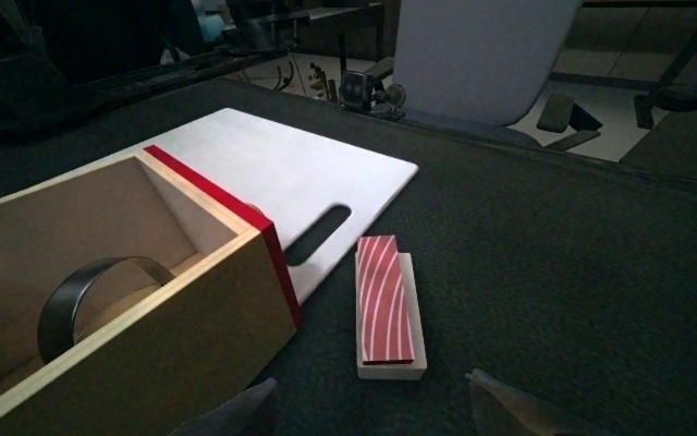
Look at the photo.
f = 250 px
Please estimate the real-world length of the toy salmon slice, taking its longest visible dimension. I need it in centimeters. Format: JSON -> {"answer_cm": 7.4}
What's the minimum gripper opening that fits around the toy salmon slice? I need it in centimeters. Format: JSON -> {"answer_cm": 2.4}
